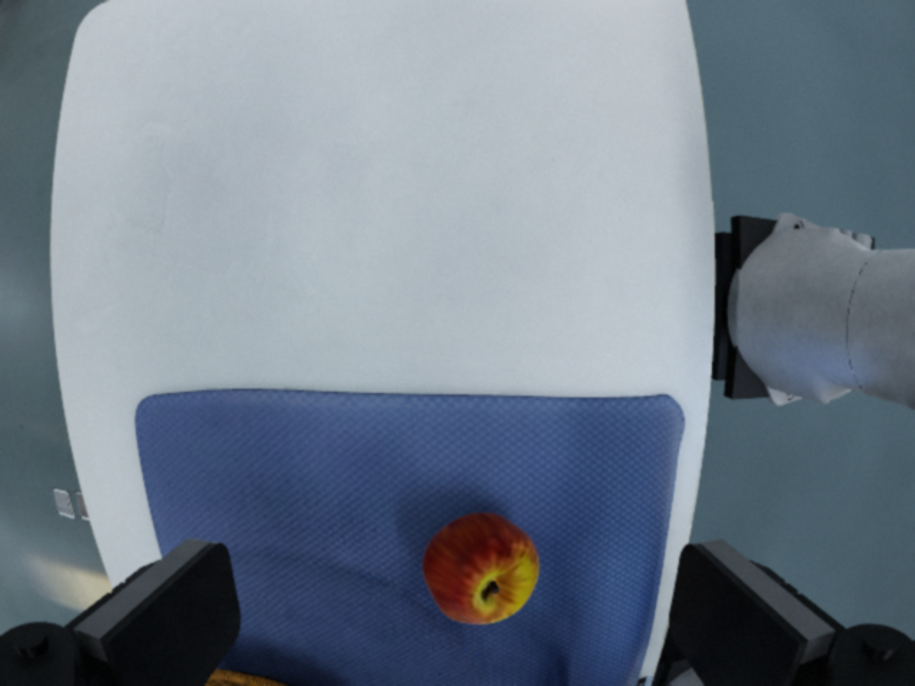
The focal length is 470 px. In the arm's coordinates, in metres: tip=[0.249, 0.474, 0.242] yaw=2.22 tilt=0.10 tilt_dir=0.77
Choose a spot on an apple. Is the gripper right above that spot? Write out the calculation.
Apple: pixel (482, 588)
Spot straight below the gripper: (452, 365)
Offset right in the image: about 0.018 m
Offset up in the image: about -0.124 m
Image right, in the arm's axes = (cos(yaw), sin(yaw)) = (cos(2.22), sin(2.22)) = (-0.605, 0.797)
Image up, in the arm's axes = (-sin(yaw), cos(yaw)) = (-0.797, -0.605)
Move = offset right * image right + offset up * image up = 0.018 * (-0.605, 0.797) + (-0.124) * (-0.797, -0.605) = (0.088, 0.089) m
Goal = tip + move = (0.249, 0.474) + (0.088, 0.089) = (0.337, 0.563) m
Length of the move = sqrt(0.088^2 + 0.089^2) = 0.125 m
Lined up (within 0.02 m)? 0.125 >= 0.02, so no
